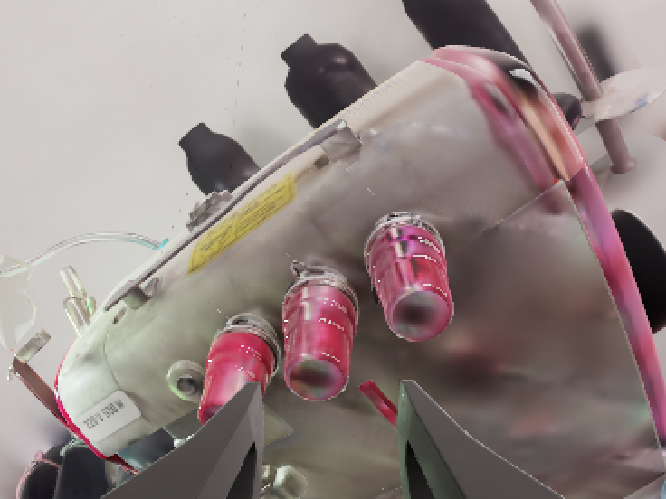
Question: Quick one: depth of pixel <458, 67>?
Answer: About 167 millimetres.

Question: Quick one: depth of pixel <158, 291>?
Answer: About 194 millimetres.

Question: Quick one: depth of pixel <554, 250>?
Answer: About 160 millimetres.

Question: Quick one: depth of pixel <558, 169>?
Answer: About 149 millimetres.

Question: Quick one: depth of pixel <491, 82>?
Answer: About 151 millimetres.

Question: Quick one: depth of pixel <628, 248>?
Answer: About 212 millimetres.

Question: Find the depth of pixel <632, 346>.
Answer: About 178 millimetres.

